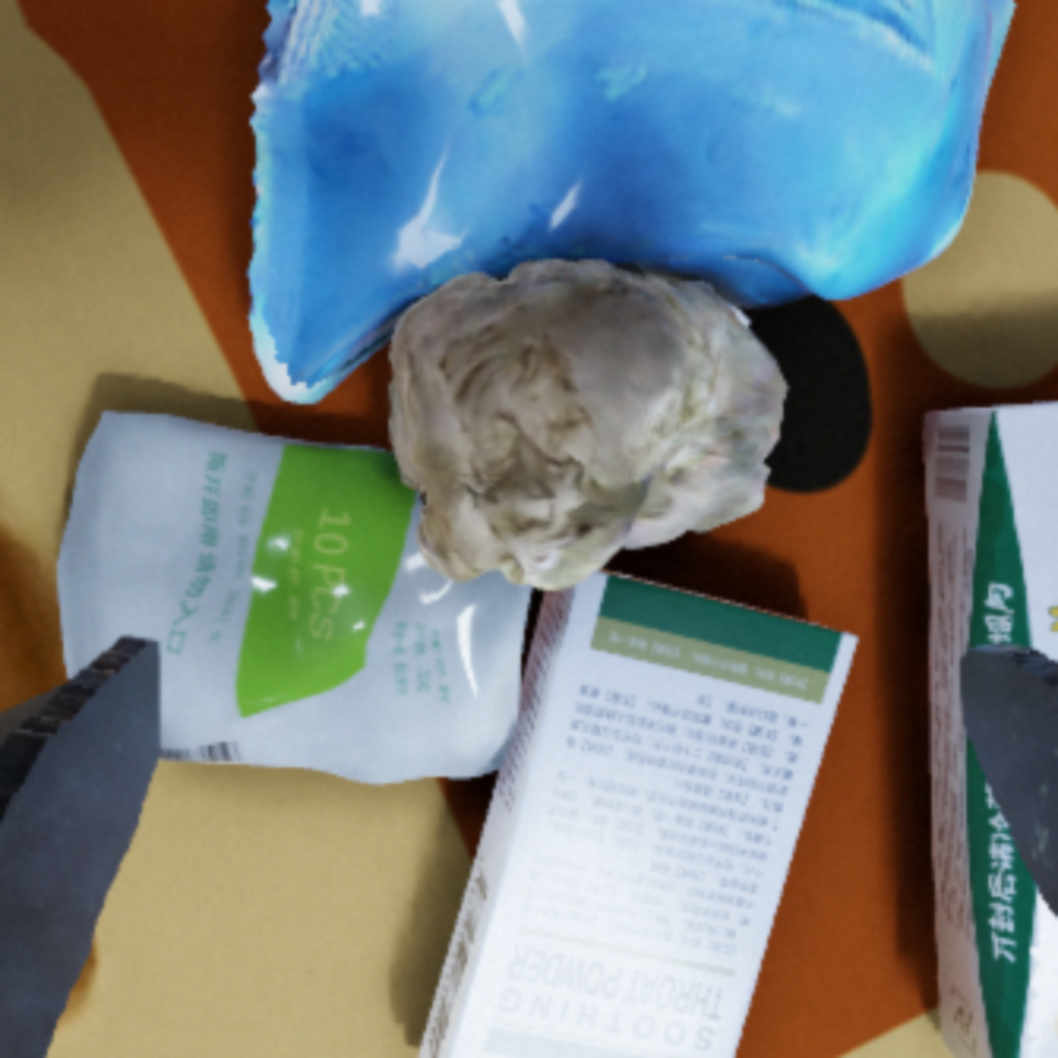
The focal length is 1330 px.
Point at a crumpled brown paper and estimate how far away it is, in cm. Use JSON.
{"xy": [535, 418], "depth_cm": 19.4}
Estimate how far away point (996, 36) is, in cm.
22.1
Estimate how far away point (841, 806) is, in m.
0.260
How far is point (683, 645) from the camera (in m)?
0.225
